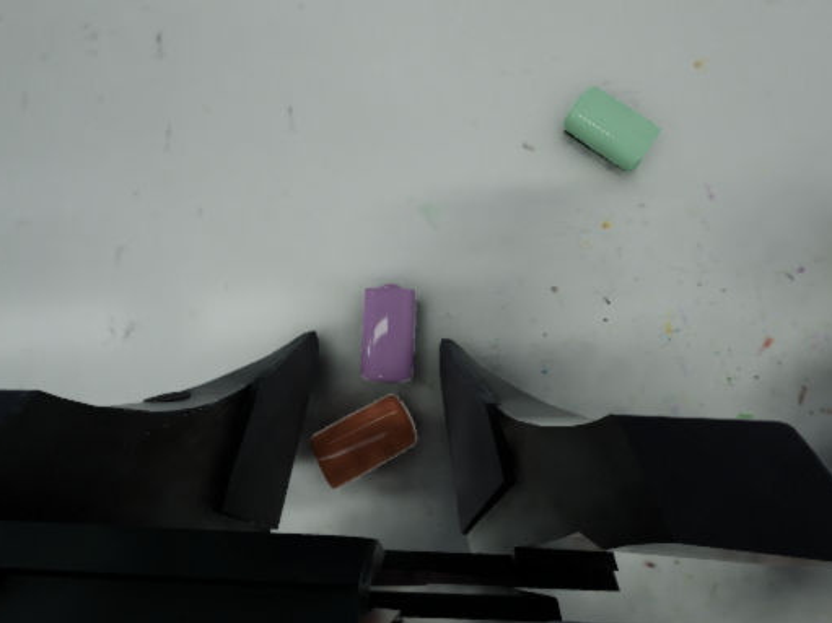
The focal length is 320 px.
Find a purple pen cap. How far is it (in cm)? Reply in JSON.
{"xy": [383, 304], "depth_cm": 14.0}
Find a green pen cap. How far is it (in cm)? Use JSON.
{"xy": [617, 137], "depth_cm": 15.3}
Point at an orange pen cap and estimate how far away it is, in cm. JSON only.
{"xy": [376, 433], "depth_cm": 13.1}
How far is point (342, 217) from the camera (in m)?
0.165
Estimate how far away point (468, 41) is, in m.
0.181
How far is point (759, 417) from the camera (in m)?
0.151
